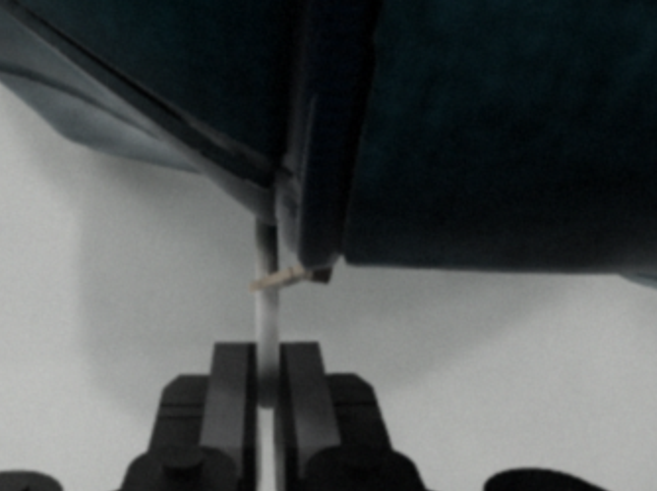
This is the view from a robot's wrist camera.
Question: For pixel (x=358, y=132) and pixel (x=227, y=464), which is farther from the camera?
Answer: pixel (x=227, y=464)

Question: Measure how far pixel (x=227, y=464) and pixel (x=162, y=40) are from each other. Give it in centimeters.
Answer: 6.1 centimetres

Question: At what distance from the camera does pixel (x=408, y=69) appear? Give it in centimeters.
Answer: 6.1 centimetres

Question: How far into the scene is pixel (x=421, y=209), counting from the camera? Give it in centimeters.
Answer: 7.2 centimetres

Question: between pixel (x=311, y=421) and pixel (x=162, y=40) which is further from camera
Answer: pixel (x=311, y=421)

